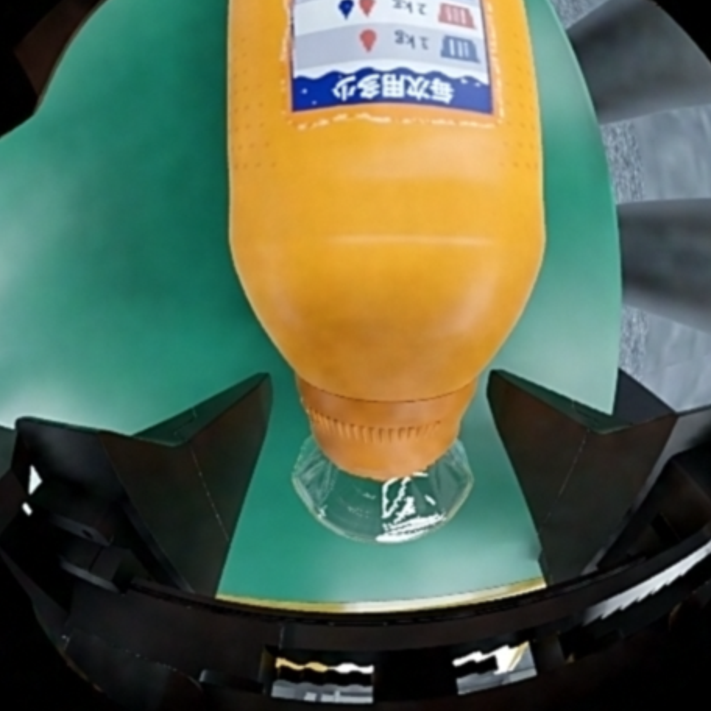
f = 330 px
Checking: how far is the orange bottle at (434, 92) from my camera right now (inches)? 2.0
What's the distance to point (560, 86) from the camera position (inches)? 3.5
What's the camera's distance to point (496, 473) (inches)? 6.2
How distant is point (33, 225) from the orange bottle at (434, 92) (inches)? 9.2
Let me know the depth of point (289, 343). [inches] 2.8
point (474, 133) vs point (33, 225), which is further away point (33, 225)
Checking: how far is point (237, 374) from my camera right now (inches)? 5.8
